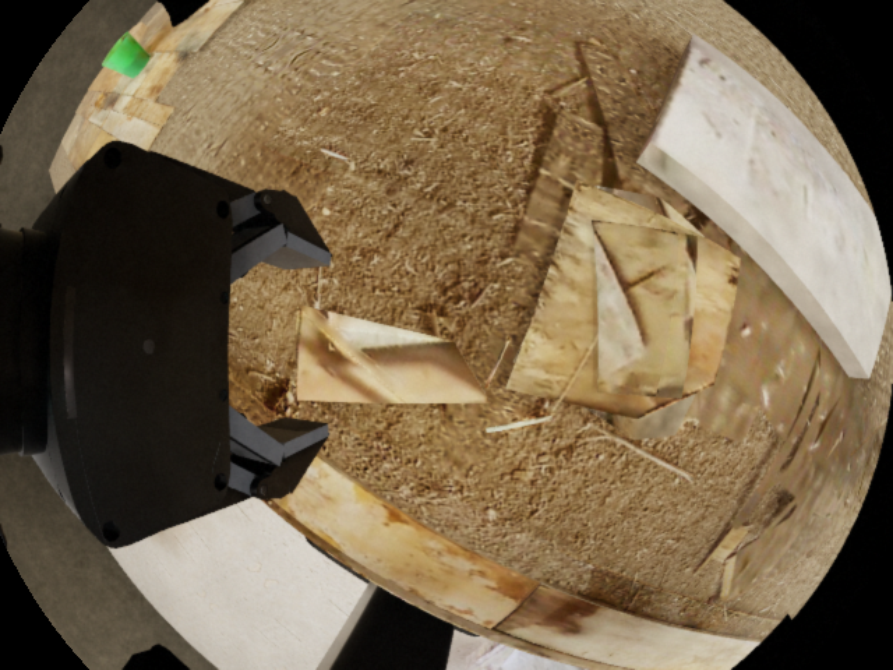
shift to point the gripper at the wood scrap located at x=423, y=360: right: 4.5 cm, down: 1.0 cm
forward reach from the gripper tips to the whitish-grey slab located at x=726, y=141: 3.3 cm
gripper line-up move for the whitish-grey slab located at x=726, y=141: right: 26.7 cm, up: 14.4 cm
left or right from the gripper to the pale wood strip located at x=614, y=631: right
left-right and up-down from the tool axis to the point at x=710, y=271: right: 24.2 cm, up: 4.9 cm
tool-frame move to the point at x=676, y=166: right: 21.5 cm, up: 11.6 cm, forward: 3.8 cm
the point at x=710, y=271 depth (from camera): 17.8 cm
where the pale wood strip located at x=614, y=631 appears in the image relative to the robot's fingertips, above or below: below
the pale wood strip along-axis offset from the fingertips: 5.7 cm
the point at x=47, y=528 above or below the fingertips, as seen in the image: below
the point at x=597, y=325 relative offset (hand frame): right: 15.3 cm, up: 1.1 cm, forward: 5.4 cm
